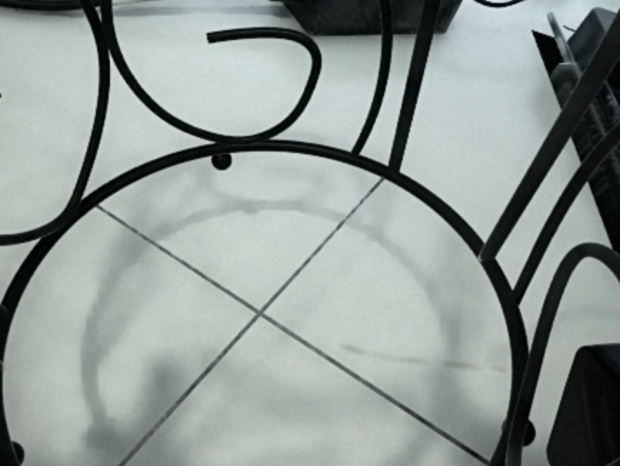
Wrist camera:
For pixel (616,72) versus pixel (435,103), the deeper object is pixel (616,72).
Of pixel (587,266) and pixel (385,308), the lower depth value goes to pixel (385,308).
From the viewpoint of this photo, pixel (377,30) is 32.5 centimeters away.
